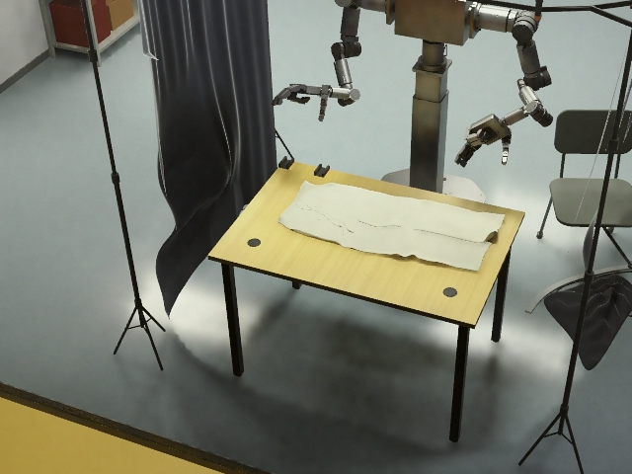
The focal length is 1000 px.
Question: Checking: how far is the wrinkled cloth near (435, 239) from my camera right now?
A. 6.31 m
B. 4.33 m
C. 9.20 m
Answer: B. 4.33 m

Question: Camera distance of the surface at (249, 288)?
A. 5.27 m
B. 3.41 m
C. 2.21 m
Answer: A. 5.27 m

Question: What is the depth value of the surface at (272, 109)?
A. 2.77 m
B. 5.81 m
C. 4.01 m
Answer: B. 5.81 m

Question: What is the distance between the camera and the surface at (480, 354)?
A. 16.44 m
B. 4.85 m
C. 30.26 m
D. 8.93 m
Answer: B. 4.85 m

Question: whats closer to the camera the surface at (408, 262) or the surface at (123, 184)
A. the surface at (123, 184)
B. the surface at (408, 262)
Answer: B. the surface at (408, 262)

